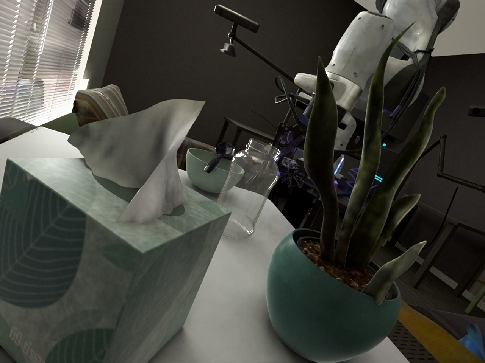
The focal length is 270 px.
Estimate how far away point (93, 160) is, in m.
0.206
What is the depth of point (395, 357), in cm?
35.6
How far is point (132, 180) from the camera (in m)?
0.204
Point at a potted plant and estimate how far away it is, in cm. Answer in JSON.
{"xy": [321, 291], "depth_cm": 25.4}
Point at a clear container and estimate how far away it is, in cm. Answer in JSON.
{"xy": [249, 172], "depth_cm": 44.4}
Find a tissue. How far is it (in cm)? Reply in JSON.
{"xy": [129, 151], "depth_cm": 21.1}
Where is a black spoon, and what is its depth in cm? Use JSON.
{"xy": [221, 149], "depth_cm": 76.6}
